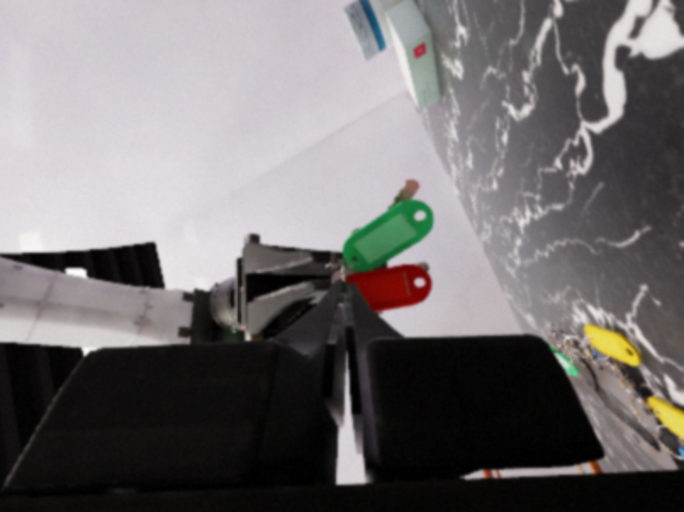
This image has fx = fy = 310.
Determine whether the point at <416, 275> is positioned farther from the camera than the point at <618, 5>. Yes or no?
yes
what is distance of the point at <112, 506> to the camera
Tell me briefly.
The distance between the lens and the point at <112, 506> is 24 millimeters.
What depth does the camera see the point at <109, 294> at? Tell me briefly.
Along the camera's viewing axis, the point at <109, 294> is 290 millimeters out.
